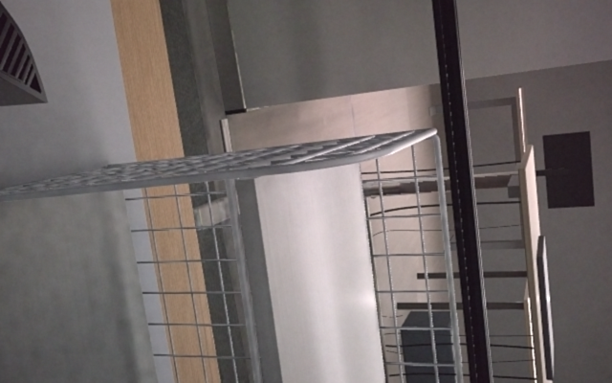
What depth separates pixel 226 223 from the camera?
1.921m

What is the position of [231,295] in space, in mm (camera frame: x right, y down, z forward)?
(-227, 318, 1915)

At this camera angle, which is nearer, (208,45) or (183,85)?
(183,85)

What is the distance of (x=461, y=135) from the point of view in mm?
1100

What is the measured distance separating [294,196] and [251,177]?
0.119 ft

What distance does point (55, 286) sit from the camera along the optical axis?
0.402 meters

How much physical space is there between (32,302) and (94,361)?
0.070 m

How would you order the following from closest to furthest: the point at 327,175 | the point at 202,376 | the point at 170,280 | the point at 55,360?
the point at 327,175 < the point at 55,360 < the point at 170,280 < the point at 202,376

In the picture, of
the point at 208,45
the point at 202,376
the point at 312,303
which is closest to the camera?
the point at 312,303

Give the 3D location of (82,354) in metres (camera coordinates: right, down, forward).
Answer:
(-0.150, 0.110, 0.419)

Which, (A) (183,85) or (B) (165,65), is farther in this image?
(A) (183,85)

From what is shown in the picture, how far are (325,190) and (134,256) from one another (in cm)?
20.0

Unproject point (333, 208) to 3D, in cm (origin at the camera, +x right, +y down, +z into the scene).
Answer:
(1.5, 0.9, 35.2)

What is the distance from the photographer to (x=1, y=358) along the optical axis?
0.360m

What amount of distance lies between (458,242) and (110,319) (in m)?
0.805

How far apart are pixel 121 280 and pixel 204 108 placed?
143.3 cm

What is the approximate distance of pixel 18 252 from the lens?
1.237 ft

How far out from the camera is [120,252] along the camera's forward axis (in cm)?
46.0

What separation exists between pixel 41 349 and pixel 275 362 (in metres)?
0.188

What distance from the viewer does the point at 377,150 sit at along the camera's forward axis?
10.53 inches

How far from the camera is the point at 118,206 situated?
1.517ft

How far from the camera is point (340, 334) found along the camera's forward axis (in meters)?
0.350

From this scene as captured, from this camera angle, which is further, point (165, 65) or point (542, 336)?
point (542, 336)
